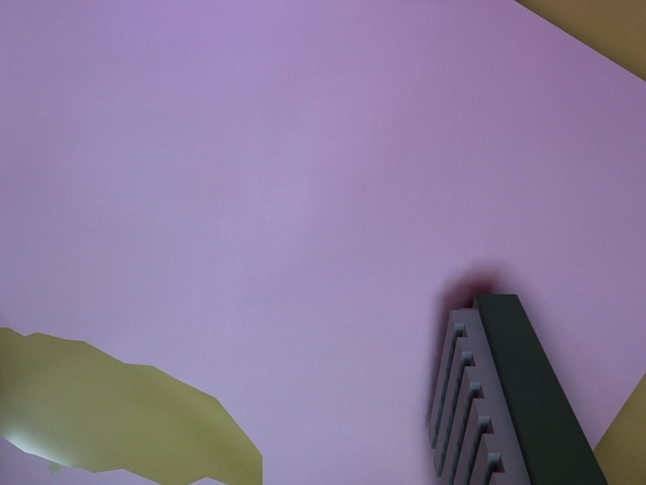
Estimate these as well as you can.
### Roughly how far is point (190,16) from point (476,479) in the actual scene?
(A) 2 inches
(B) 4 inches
A

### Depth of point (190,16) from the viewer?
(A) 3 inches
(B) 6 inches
A

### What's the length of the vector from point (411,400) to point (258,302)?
1 inch.

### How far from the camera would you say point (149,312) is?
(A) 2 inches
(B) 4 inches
B

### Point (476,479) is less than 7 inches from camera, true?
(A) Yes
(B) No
A

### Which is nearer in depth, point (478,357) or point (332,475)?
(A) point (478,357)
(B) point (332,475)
A

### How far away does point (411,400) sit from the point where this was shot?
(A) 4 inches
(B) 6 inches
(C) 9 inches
A

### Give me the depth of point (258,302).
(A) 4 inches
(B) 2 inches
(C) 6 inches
A

